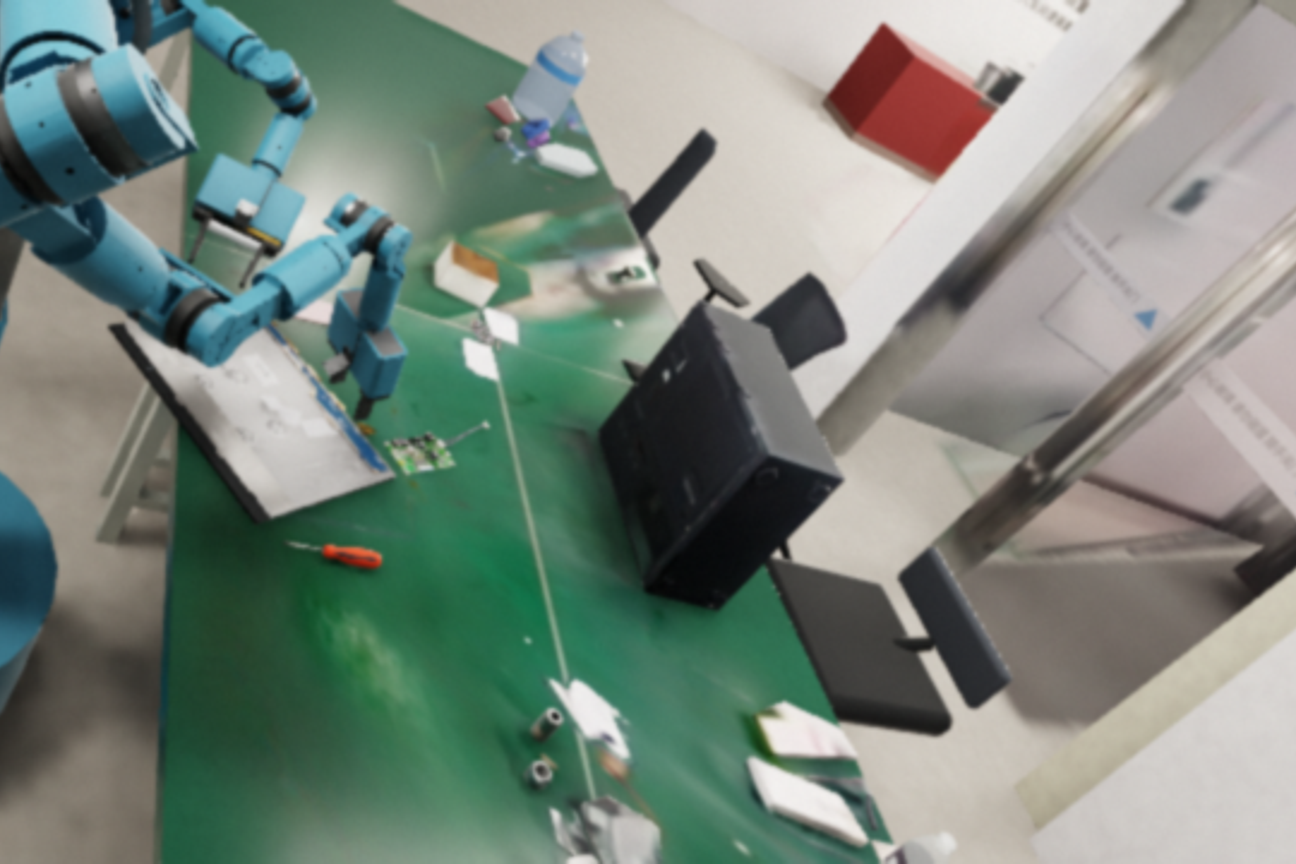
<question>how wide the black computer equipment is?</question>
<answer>Approx. 42 centimetres.</answer>
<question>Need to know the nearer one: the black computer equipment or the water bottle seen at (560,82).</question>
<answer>The black computer equipment.</answer>
